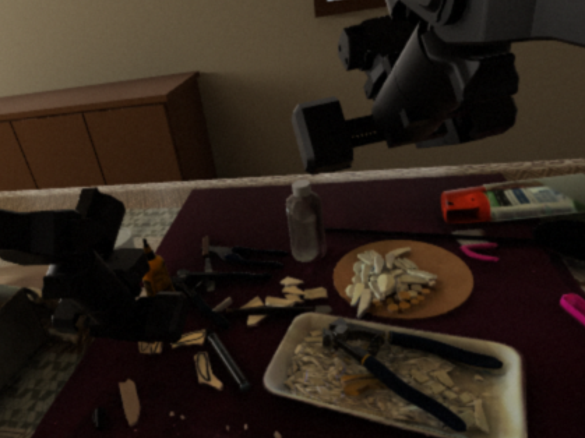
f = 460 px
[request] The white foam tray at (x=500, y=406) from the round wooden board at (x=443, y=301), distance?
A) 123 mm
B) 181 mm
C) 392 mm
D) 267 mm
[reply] B)
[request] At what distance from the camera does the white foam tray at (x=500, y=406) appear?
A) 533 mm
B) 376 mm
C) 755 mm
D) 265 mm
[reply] A)
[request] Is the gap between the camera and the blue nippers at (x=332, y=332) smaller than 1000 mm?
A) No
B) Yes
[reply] B)
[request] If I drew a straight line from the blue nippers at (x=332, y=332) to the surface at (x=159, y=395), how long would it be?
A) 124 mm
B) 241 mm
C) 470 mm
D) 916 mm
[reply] B)
